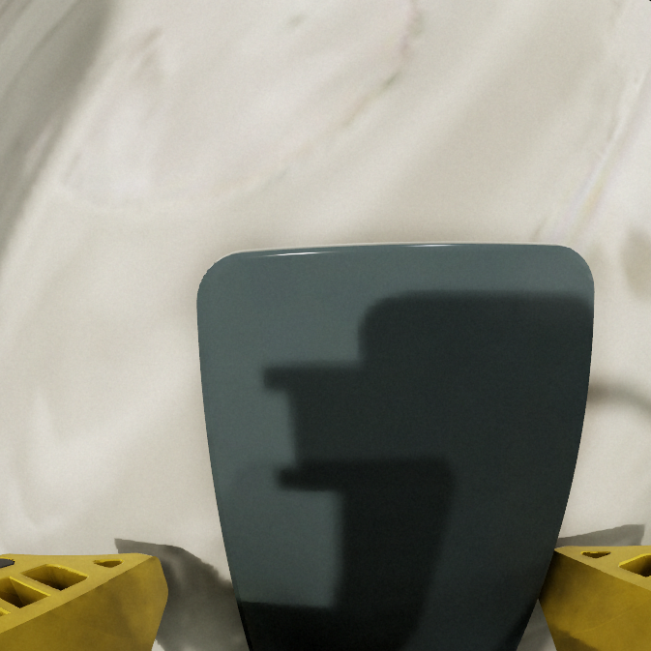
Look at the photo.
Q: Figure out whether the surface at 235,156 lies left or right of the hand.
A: In this image, the surface at 235,156 sits on the gripper's left.
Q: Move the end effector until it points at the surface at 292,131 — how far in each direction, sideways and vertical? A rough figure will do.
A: The lateral and vertical move bringing the gripper in line with the surface at 292,131 is 1 cm left and 10 cm up.
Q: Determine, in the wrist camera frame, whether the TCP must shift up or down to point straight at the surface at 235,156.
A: To aim directly at the surface at 235,156, the end effector must shift, in its own camera frame, up.
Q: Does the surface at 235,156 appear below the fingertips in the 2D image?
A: No.
